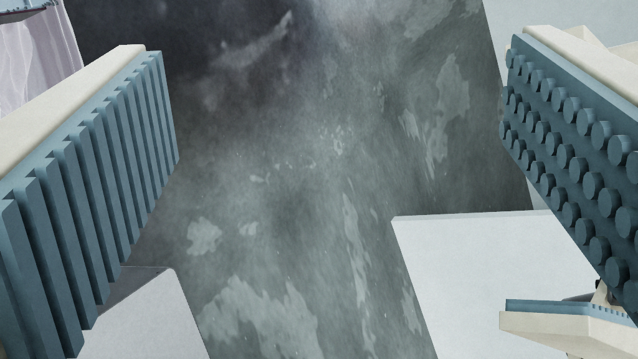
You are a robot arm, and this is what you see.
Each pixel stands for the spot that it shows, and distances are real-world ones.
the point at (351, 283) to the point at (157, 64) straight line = 5 feet
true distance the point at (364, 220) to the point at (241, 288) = 2 feet
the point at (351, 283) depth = 5 feet
